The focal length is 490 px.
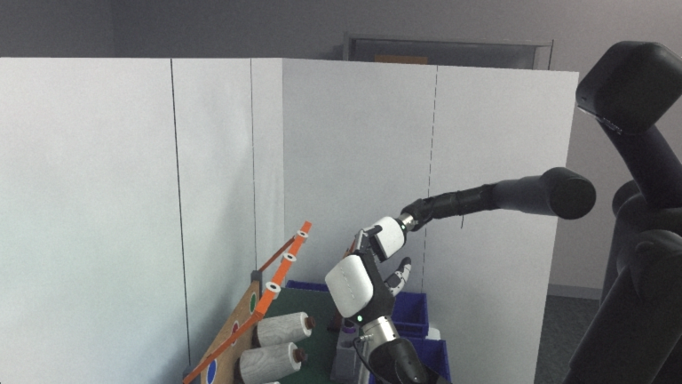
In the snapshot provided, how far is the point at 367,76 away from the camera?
1564 mm

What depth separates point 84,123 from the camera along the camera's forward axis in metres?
0.695

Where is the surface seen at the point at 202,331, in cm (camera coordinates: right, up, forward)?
(-30.7, -30.7, 109.0)

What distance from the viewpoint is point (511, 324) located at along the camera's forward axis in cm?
166.3

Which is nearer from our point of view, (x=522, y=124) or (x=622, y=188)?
(x=622, y=188)

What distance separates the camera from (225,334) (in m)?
0.919

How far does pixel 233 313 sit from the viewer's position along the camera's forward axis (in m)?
0.995

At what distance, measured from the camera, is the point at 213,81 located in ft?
3.459

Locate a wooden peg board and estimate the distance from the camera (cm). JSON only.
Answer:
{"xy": [242, 340], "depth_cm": 104.0}

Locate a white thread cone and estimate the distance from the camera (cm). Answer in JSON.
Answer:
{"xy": [249, 362], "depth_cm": 96.4}

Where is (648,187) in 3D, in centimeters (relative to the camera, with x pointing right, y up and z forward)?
(48.1, 0.8, 77.0)

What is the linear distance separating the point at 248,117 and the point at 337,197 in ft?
1.735

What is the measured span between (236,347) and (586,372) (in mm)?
647

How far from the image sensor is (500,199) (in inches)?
49.71

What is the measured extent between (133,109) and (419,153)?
0.988 meters

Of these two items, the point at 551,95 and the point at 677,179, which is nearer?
the point at 677,179

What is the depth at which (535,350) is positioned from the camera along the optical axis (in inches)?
65.61

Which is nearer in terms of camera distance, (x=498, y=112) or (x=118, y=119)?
(x=118, y=119)

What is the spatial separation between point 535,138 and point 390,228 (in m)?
0.584
